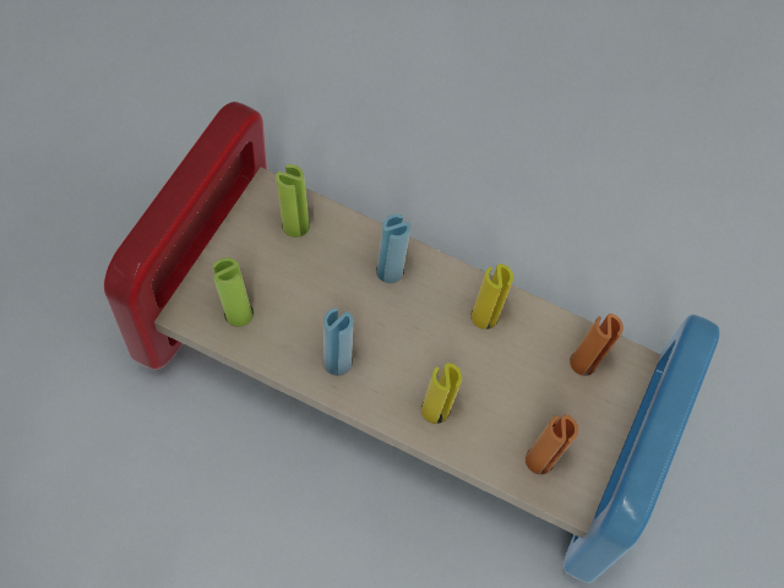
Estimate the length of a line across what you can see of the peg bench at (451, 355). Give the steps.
Real size: about 23.2 cm
Endpoints: (149, 206), (671, 463)
Apparent size = sqrt((671 - 149)^2 + (463 - 206)^2) = 582 px
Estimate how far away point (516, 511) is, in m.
0.498
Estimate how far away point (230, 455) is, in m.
0.493
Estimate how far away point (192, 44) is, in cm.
59.0
